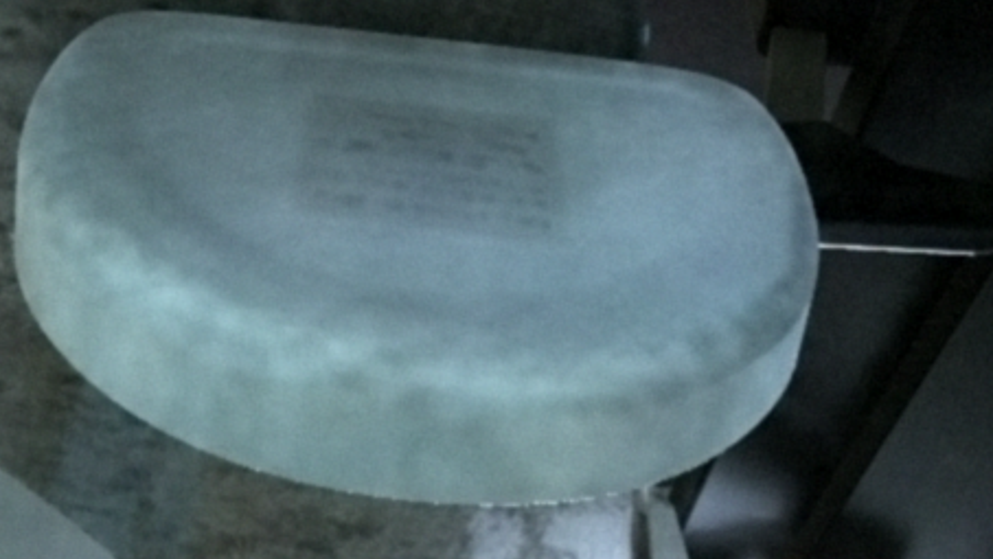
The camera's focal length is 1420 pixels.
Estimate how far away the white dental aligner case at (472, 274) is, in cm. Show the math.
Actual size ≈ 6.9 cm
Endpoints: (15, 224), (808, 312)
Size in the image = √((808 − 15)² + (312 − 224)²) = 798 px
Distance from the camera = focal length × actual size ÷ size in the image = 1420 × 6.9 ÷ 798 = 12.3 cm
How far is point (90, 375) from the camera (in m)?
0.119
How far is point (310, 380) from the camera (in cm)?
10.9
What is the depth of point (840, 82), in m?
1.356
